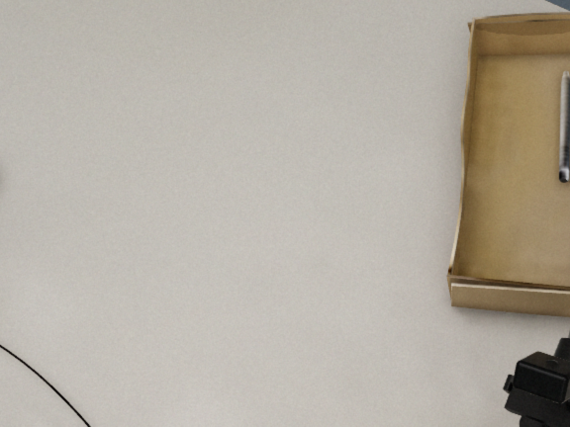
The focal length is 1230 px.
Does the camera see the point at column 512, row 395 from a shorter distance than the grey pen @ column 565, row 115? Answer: yes
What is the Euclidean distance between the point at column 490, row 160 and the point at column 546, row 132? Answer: 0.07 m
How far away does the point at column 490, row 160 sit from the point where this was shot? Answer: 1.34 m
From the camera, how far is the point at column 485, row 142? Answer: 1.35 m
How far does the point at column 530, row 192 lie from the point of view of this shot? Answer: 1.31 m
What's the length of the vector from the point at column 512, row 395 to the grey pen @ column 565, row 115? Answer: 0.44 m
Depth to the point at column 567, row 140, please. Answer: 1.32 m
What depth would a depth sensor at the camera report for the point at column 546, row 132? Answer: 1.34 m
